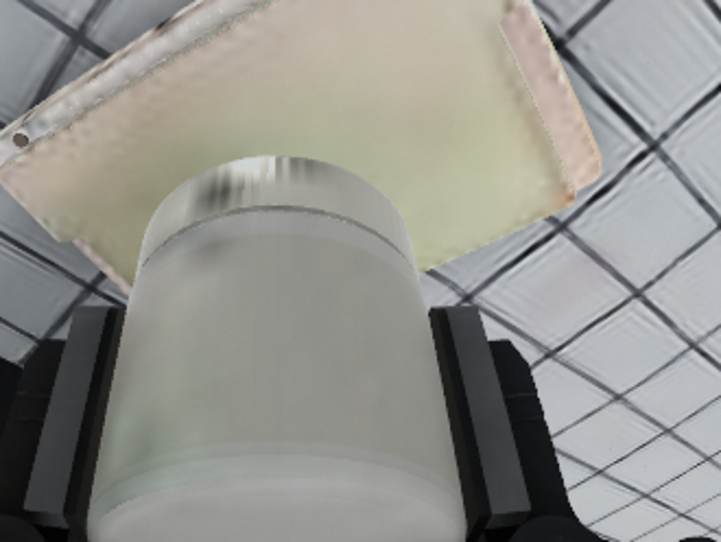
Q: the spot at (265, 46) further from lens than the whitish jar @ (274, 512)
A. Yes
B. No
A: A
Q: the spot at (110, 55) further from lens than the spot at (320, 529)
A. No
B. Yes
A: B
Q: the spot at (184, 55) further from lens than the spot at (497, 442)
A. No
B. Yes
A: B
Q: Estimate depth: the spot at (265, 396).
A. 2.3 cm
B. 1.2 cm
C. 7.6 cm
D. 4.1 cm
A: C
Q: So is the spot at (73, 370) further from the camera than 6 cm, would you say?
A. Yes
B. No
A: A
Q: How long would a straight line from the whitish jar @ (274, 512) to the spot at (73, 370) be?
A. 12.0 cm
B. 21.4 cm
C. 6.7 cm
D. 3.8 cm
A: D
